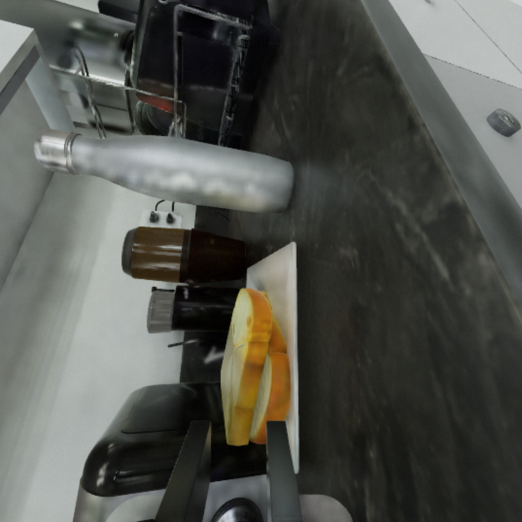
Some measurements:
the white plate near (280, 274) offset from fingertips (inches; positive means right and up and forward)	(1.4, 2.3, 6.9)
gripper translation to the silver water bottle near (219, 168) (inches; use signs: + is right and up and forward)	(-1.2, 6.7, 6.1)
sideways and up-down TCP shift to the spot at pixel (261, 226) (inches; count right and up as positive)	(0.7, 5.2)
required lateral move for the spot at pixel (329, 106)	right
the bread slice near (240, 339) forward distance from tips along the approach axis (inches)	6.6
